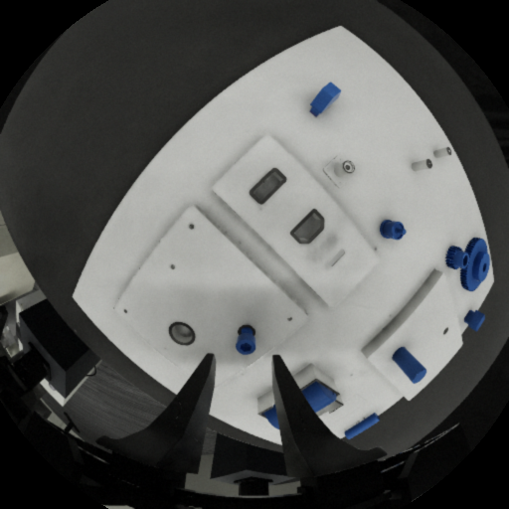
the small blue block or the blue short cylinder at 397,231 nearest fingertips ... the blue short cylinder
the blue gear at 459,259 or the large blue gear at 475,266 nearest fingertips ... the blue gear
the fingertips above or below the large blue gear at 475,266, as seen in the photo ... below
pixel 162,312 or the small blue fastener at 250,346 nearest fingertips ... the small blue fastener at 250,346
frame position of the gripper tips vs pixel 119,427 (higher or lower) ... higher
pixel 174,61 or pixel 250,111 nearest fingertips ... pixel 250,111
